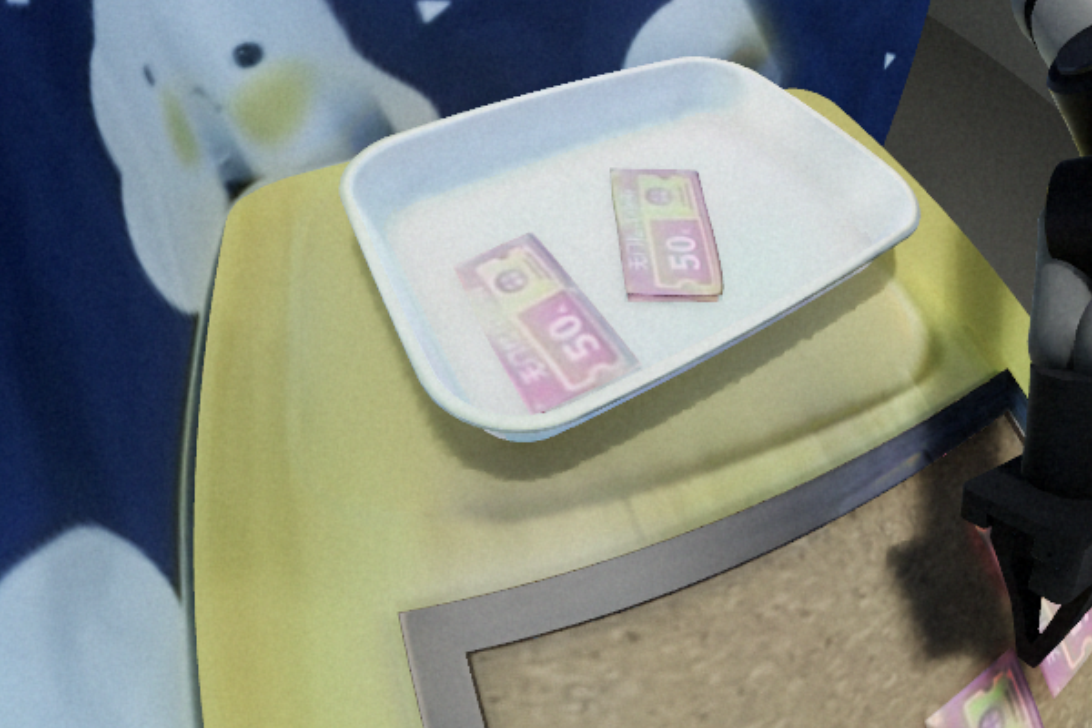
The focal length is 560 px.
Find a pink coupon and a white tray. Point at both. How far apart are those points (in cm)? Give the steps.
Pink coupon: pixel (530, 295), depth ≈ 34.9 cm
White tray: pixel (759, 192), depth ≈ 40.0 cm
Offset in the image plane ≈ 20.5 cm
Depth offset = 40.0 − 34.9 = 5.1 cm
Straight-line distance = √(offset in the image plane² + depth offset²) = √(20.5² + 5.1²) = 21.1 cm
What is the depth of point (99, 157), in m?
0.279
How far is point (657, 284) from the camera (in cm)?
34.1
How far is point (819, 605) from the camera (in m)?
0.204
